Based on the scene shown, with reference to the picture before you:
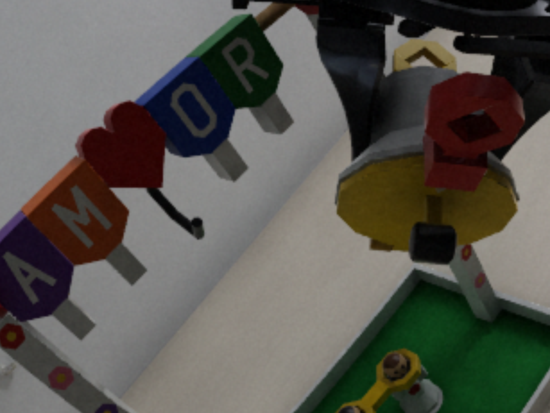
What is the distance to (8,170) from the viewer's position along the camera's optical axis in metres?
0.500

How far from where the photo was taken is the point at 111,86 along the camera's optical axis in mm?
554

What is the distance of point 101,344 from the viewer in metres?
0.575

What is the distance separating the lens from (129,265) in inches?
9.69

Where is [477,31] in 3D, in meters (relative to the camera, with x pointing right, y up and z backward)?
(0.064, 0.056, -0.173)

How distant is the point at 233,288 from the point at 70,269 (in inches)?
15.99

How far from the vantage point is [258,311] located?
57.7 centimetres

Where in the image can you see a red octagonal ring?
(450, 131)

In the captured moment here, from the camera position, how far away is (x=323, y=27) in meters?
0.203

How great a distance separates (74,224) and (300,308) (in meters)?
0.348

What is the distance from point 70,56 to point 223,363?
33.0cm

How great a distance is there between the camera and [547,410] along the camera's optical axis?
0.336 meters

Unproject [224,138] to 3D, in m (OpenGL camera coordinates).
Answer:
(-0.023, 0.030, -0.260)

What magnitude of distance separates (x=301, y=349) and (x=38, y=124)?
0.318m

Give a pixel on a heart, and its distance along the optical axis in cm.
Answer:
(126,133), 23.4 cm

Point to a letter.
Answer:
(2, 263)

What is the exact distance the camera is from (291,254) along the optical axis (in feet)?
2.029
